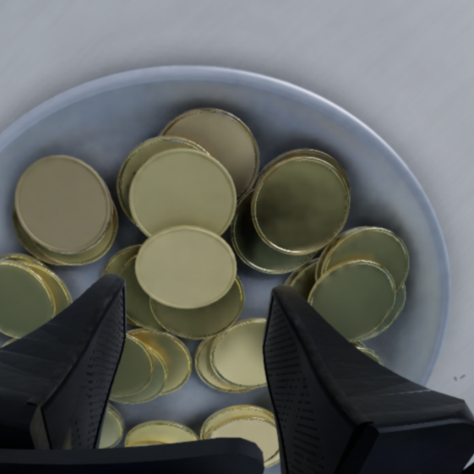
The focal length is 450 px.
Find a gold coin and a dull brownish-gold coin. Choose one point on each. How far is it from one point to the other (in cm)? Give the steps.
Gold coin: pixel (171, 255), depth ≈ 14.3 cm
Dull brownish-gold coin: pixel (73, 215), depth ≈ 14.4 cm
Offset in the image plane ≈ 3.5 cm
Depth offset = 14.4 - 14.3 = 0.1 cm
Distance = √(offset in the image plane² + depth offset²) = √(3.5² + 0.1²) = 3.5 cm
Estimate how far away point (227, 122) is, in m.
0.137
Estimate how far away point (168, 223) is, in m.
0.141
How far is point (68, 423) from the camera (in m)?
0.066
